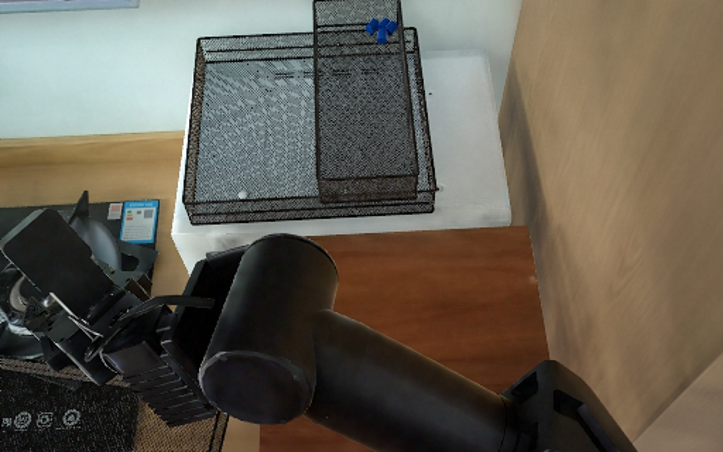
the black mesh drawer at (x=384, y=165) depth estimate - 35.3 in
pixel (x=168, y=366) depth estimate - 20.5 in
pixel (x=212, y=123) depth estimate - 39.3 in
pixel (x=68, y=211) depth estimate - 47.1 in
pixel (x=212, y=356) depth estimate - 18.6 in
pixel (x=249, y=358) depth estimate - 18.5 in
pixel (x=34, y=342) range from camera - 40.6 in
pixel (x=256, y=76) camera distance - 41.0 in
